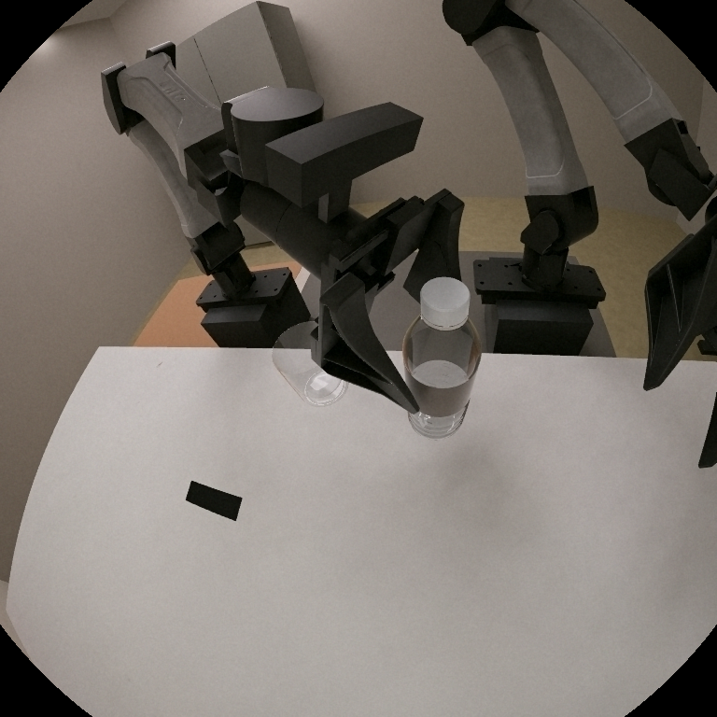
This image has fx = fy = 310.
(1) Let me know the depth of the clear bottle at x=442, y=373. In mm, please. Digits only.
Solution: 192
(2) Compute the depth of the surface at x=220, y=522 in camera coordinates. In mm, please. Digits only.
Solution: 287
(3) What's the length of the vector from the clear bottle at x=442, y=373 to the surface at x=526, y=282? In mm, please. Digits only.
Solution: 269
